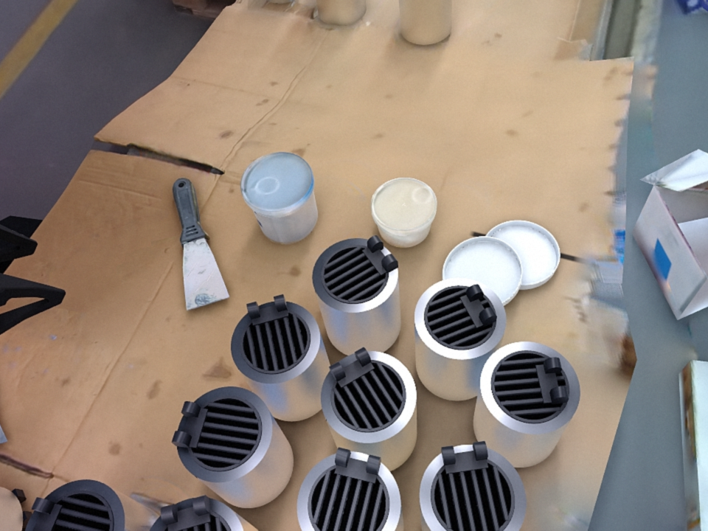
additional distance the open white box at (698, 205) beyond the spot at (519, 386): 9.4 in
the putty knife at (207, 277) observed depth: 29.8 in
depth to the silver cylinder at (296, 372): 22.7 in
farther item, the spot at (284, 367) vs the small white tub at (403, 220): the small white tub at (403, 220)
depth separation the spot at (338, 386) to the spot at (630, 428): 5.1 in
front-most of the spot at (557, 367), the spot at (588, 25): the spot at (557, 367)
